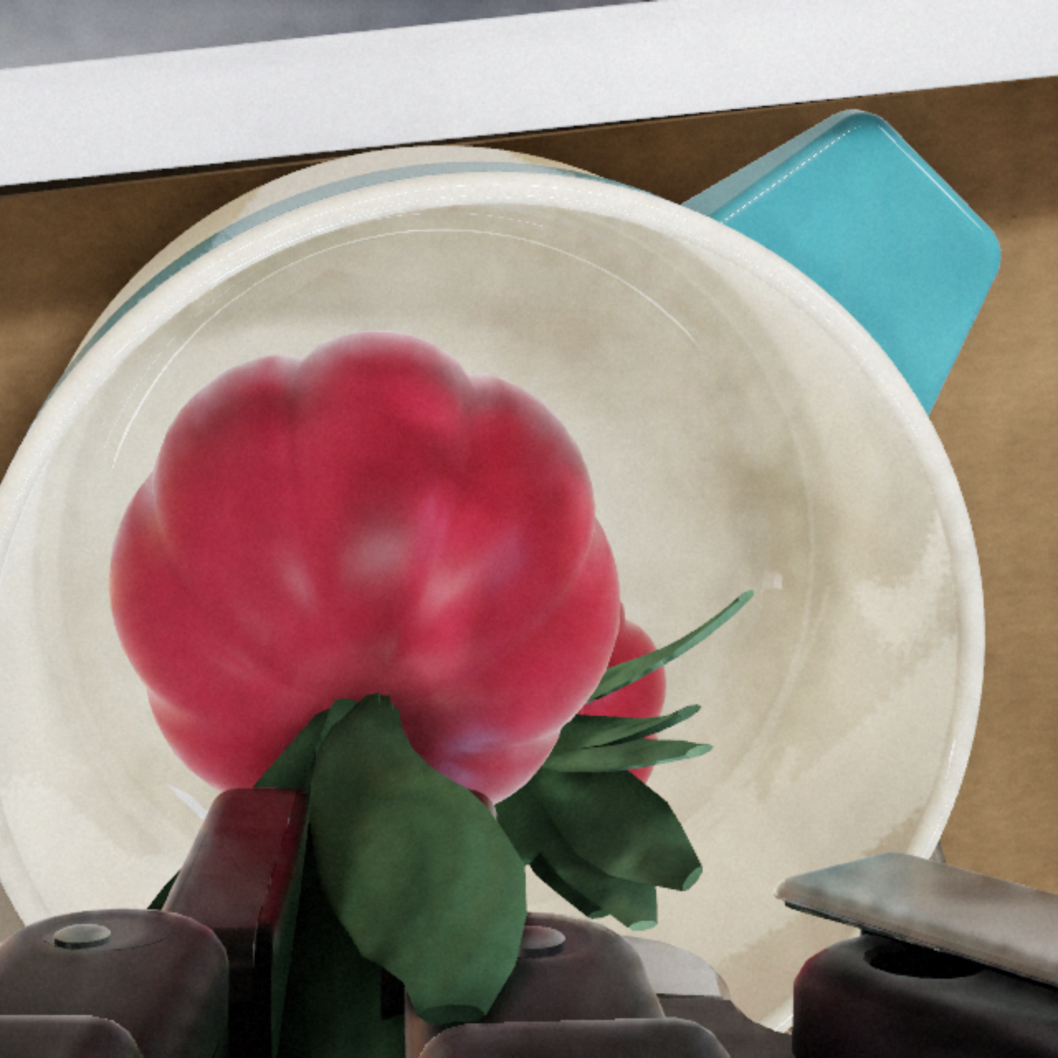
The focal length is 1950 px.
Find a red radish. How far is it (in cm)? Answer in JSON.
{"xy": [326, 538], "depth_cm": 14.3}
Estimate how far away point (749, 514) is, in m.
0.290
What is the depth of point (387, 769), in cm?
13.2
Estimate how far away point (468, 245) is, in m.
0.274
